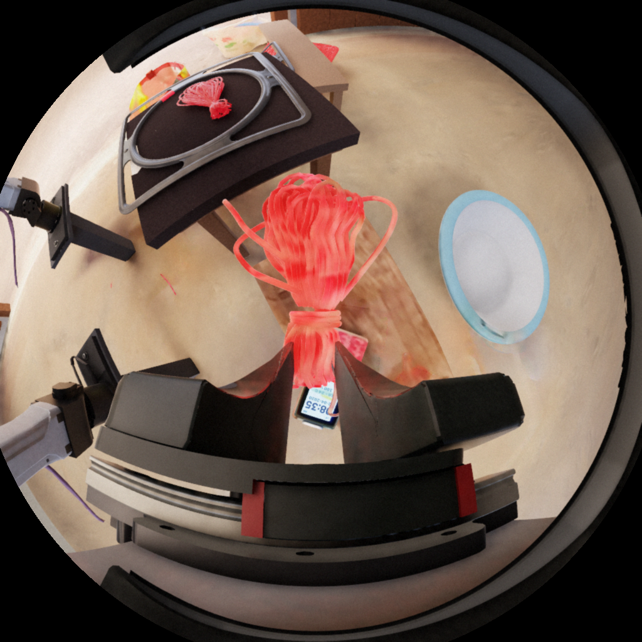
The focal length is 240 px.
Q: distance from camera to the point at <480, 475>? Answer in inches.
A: 23.3 inches
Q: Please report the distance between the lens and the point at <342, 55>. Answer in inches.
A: 23.9 inches
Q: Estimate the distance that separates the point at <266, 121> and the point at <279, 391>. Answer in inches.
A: 14.2 inches
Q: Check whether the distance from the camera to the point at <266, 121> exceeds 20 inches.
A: no
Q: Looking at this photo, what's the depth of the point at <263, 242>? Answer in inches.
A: 5.1 inches
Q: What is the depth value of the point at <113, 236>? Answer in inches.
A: 19.1 inches
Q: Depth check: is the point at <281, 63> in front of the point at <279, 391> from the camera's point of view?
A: no
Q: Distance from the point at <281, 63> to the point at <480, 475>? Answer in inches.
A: 50.3 inches
